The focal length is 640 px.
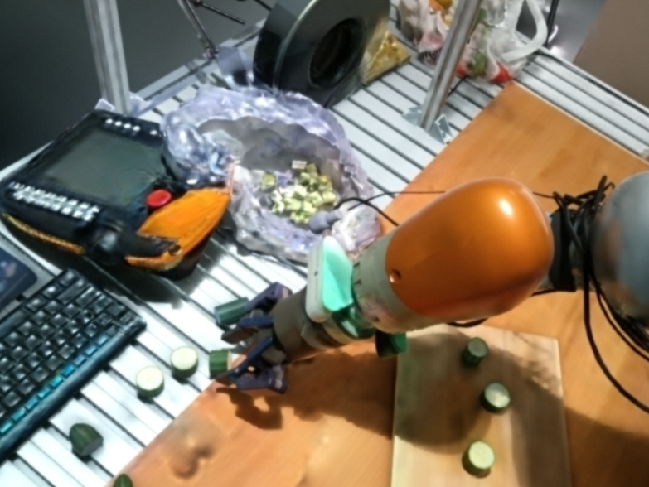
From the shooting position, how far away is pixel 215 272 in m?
0.910

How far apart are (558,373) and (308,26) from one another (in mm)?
614

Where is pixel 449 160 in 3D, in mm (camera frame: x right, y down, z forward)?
(221, -146, 1109)

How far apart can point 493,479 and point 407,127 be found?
636mm

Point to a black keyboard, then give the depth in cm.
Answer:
(29, 354), 78.2 cm

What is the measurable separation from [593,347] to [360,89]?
78.0 cm

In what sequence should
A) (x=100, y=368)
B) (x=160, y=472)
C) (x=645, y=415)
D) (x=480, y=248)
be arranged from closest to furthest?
(x=480, y=248) → (x=160, y=472) → (x=100, y=368) → (x=645, y=415)

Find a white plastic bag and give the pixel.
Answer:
(497,31)

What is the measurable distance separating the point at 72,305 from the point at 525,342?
60.7cm

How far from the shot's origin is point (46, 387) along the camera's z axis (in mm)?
756

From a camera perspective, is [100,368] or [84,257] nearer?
[100,368]

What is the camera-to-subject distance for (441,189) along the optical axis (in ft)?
3.492

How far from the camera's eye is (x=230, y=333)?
801 millimetres

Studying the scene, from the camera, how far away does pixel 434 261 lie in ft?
1.829

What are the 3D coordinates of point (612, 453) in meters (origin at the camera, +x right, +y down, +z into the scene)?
(0.389, 0.284, 0.819)

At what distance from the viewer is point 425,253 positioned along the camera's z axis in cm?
56.4

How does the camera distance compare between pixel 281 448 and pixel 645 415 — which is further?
pixel 645 415

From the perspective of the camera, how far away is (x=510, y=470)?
77.0 centimetres

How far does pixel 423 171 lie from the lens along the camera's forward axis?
3.570ft
